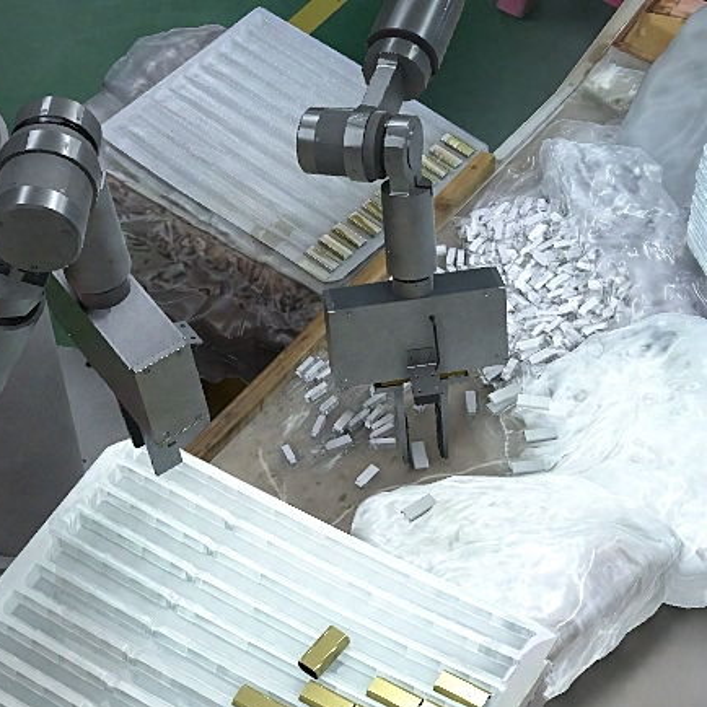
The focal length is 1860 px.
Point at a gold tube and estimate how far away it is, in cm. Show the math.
Position in the image: (311, 667)
Endpoints: (305, 672), (341, 632)
Apparent size = √((341 − 305)² + (672 − 632)²) = 54 px
Physical size ≈ 4.1 cm
Distance = focal length × physical size / apparent size = 1860 × 4.1 / 54 = 141.2 cm
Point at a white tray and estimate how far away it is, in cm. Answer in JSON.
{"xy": [235, 150], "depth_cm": 233.5}
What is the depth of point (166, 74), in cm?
244.9
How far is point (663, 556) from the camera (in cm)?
160.6
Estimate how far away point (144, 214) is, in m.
2.31
